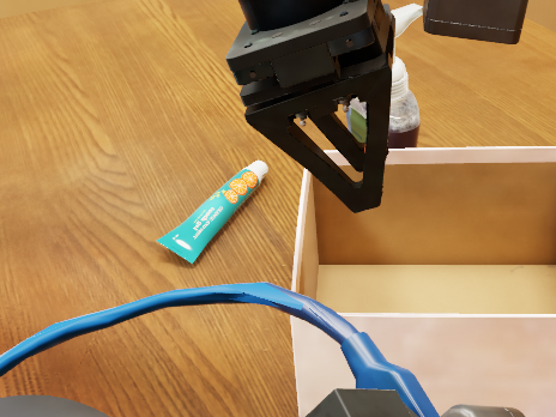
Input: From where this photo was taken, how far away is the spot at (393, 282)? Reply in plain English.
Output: Roughly 685 mm.
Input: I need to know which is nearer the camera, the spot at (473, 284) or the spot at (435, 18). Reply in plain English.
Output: That would be the spot at (435, 18).
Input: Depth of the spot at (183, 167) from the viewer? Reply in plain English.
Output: Estimated at 858 mm.
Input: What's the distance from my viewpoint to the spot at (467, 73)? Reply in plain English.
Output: The camera is 989 mm from the spot at (467, 73).
